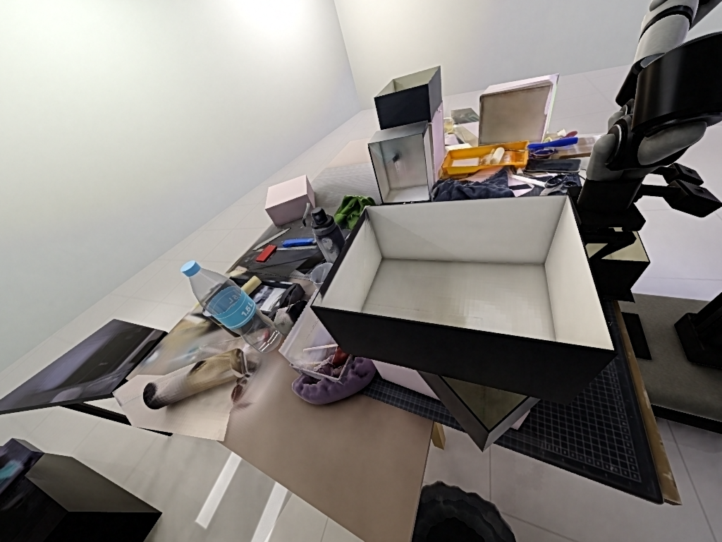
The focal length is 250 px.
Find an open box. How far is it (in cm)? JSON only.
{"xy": [429, 296], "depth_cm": 38.0}
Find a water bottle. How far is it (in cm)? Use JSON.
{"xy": [221, 292], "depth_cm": 52.5}
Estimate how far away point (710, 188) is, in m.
1.536
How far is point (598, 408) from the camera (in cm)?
40.9
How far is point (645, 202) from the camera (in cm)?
160.3
